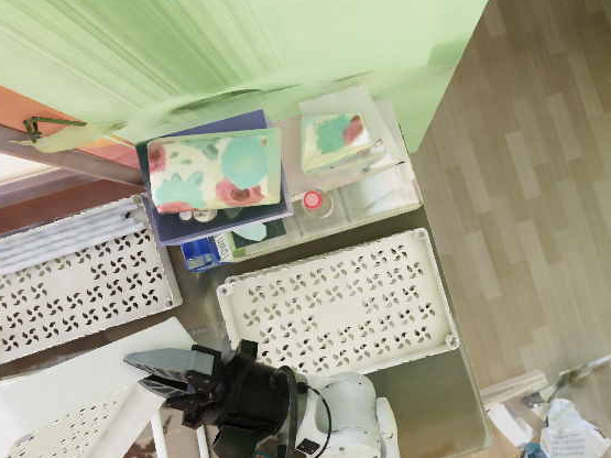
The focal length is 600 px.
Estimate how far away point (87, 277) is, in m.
1.044
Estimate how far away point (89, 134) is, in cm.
68.5
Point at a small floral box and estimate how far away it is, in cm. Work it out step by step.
Pixel: (333, 138)
Endpoints: (300, 146), (370, 139)
Size in the image = √((370 − 300)² + (146 − 139)²) = 70 px
Physical size ≈ 9.4 cm
Depth = focal length × physical size ÷ size in the image = 600 × 9.4 ÷ 70 = 80.6 cm
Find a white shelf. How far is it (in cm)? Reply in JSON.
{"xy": [93, 369], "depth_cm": 57.4}
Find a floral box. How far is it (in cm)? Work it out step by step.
Pixel: (199, 173)
Endpoints: (149, 177), (280, 165)
Size in the image = √((280 − 149)² + (177 − 165)²) = 132 px
Physical size ≈ 15.9 cm
Depth = focal length × physical size ÷ size in the image = 600 × 15.9 ÷ 132 = 72.3 cm
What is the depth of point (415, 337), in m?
1.005
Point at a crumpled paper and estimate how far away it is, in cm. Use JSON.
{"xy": [560, 437], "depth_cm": 169.0}
